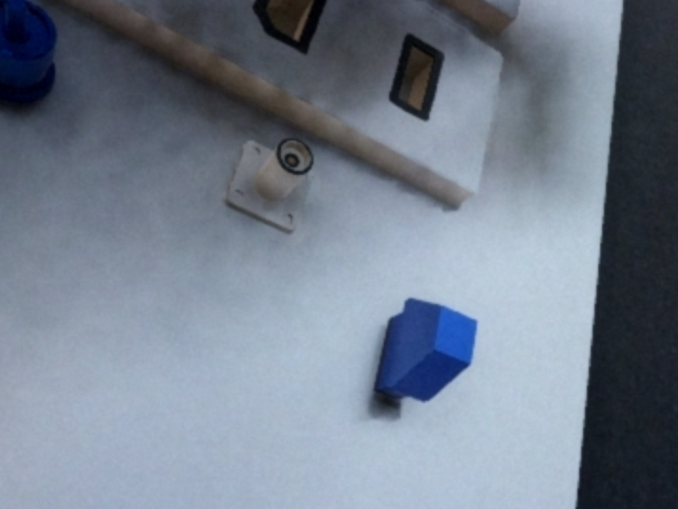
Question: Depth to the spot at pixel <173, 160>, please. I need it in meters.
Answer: approximately 0.145 meters

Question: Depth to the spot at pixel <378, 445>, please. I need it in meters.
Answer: approximately 0.144 meters

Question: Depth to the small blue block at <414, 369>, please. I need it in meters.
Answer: approximately 0.132 meters

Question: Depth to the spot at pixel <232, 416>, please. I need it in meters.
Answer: approximately 0.132 meters

